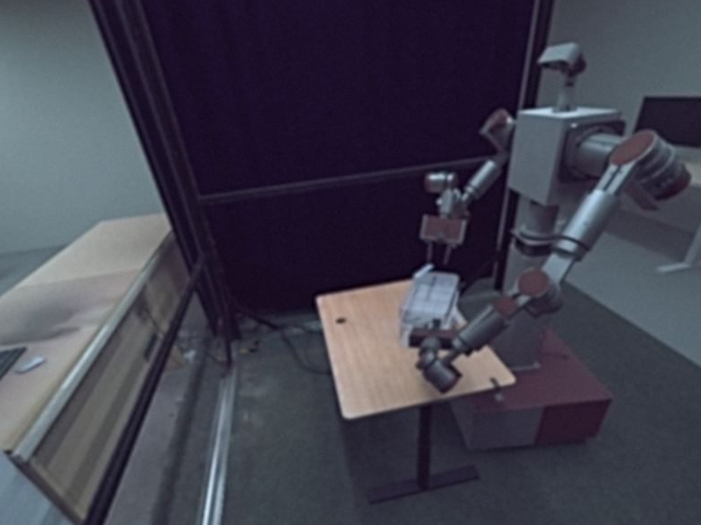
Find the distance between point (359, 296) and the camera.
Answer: 173 cm
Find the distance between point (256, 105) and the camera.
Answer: 225 cm
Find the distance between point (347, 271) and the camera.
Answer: 273 cm
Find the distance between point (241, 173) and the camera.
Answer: 238 cm
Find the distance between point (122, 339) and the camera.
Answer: 157 cm
